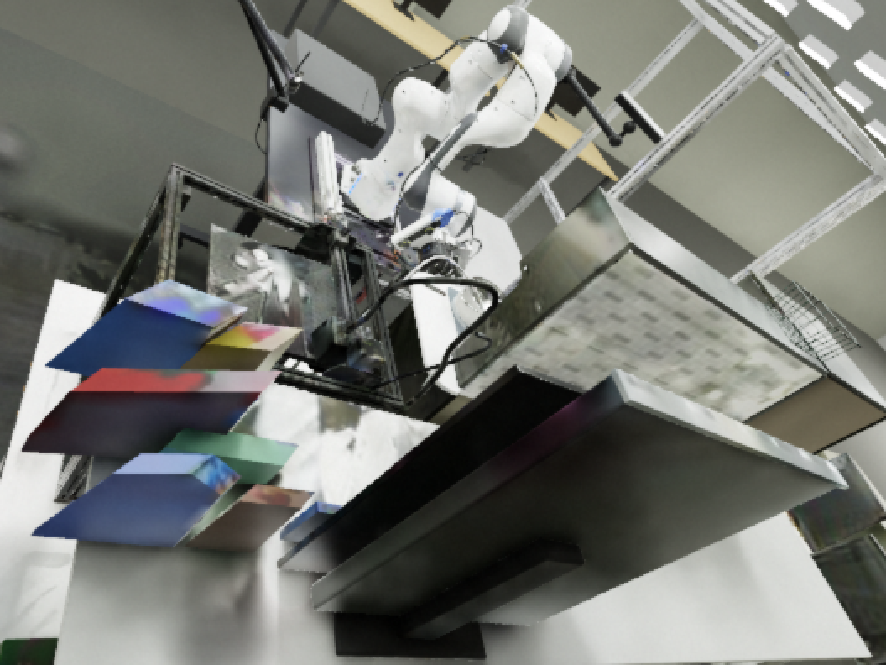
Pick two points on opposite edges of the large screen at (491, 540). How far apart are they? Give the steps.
Physical size ~ 46.3 cm
Edges: (332, 616), (742, 423)
Size in pixels = sqrt((742 - 332)**2 + (616 - 423)**2) = 453 px
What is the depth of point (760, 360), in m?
1.06
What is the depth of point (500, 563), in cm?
60.8
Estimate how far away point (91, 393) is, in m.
0.55
